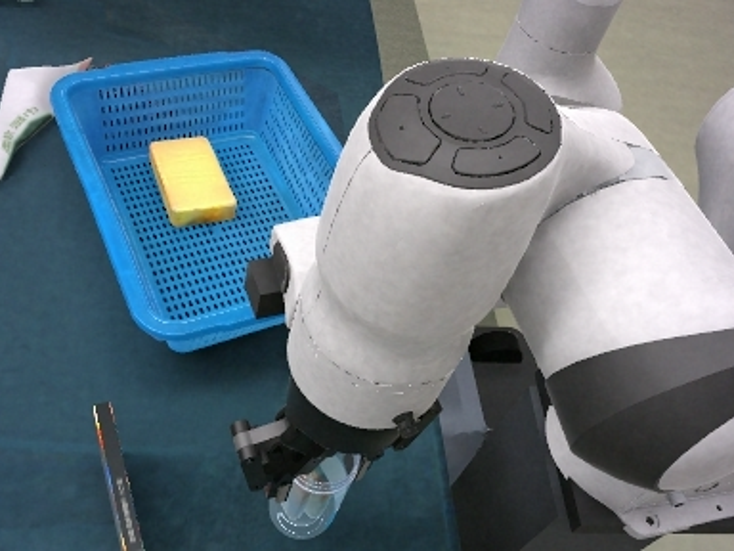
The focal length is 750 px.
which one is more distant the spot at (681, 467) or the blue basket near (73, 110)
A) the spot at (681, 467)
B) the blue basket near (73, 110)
B
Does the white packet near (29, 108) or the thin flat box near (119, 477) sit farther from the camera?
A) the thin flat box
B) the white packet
B
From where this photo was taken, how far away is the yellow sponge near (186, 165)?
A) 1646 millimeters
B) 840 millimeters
B
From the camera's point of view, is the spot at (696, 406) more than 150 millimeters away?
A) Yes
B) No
A
